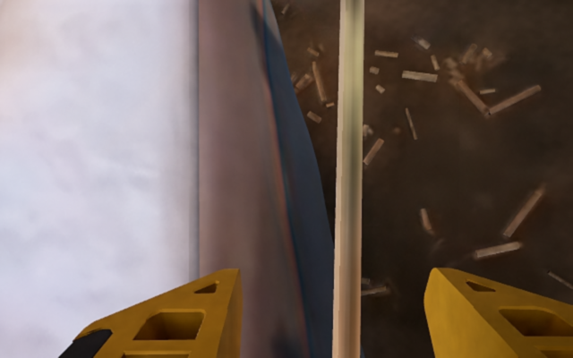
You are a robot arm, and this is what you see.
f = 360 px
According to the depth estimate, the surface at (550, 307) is 7.1 cm from the camera.
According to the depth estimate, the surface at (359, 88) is 11.4 cm from the camera.
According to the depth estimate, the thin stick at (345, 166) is 11.1 cm from the camera.
